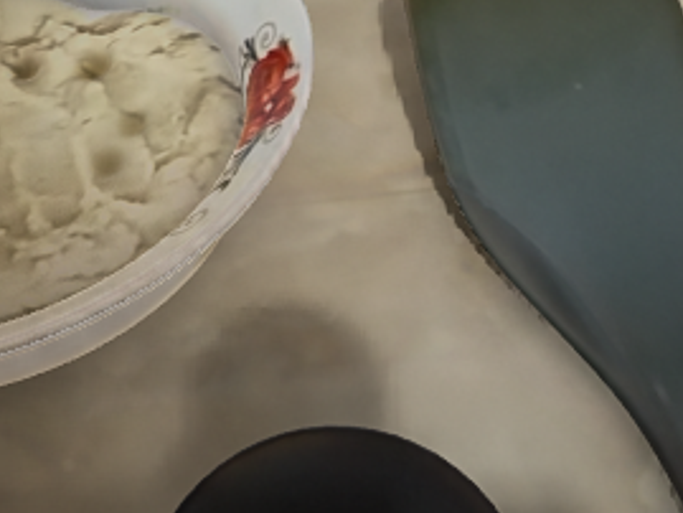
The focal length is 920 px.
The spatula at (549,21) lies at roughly 0.291 m from the camera.
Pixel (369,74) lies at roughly 0.342 m from the camera.
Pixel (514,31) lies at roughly 0.290 m from the camera.
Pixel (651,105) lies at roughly 0.287 m from the camera.
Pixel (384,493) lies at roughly 0.127 m from the camera.
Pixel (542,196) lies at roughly 0.278 m from the camera.
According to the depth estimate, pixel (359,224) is 0.297 m from the camera.
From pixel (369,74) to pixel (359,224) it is 0.073 m.
